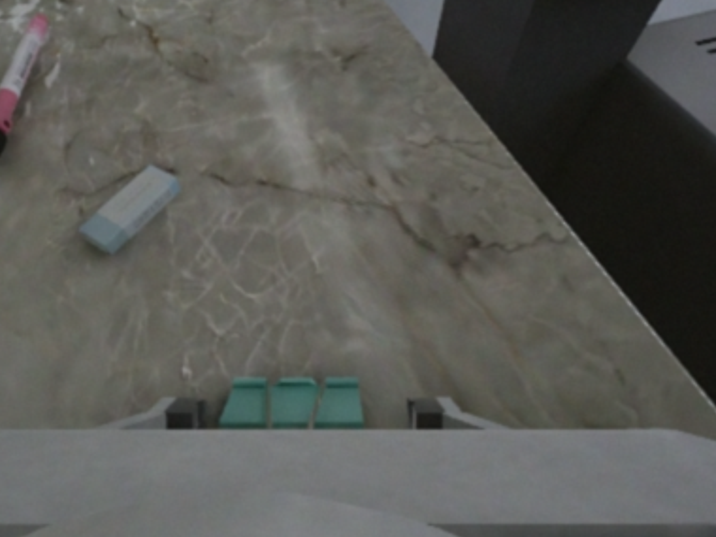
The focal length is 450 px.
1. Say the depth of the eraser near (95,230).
209 mm, roughly.
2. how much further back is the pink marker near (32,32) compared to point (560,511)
Around 204 mm, I think.
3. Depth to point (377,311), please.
About 207 mm from the camera.
